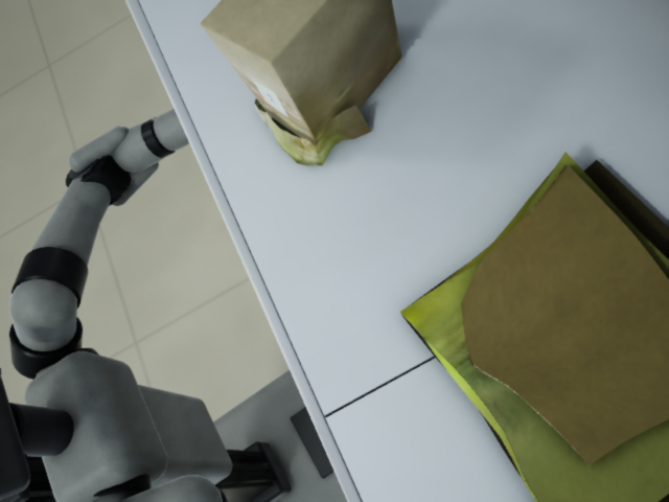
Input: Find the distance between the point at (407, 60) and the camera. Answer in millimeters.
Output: 589 mm
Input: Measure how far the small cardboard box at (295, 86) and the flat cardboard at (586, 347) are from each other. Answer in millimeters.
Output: 307 mm
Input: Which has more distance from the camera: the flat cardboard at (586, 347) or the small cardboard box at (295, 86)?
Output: the small cardboard box
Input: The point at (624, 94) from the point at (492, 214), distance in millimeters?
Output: 162 mm
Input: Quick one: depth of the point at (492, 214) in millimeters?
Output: 507 mm
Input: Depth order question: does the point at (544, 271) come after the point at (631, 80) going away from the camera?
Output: no
